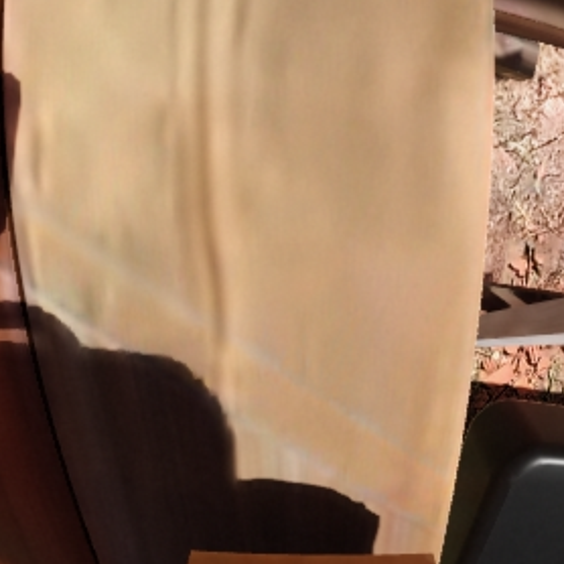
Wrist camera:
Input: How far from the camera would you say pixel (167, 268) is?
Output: about 4.8 in
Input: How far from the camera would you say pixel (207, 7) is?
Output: about 4.1 in
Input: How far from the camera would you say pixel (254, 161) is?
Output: about 4.5 in
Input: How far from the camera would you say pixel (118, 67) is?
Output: about 4.3 in
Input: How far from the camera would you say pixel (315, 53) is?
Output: about 4.2 in
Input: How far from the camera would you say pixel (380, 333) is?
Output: about 4.8 in
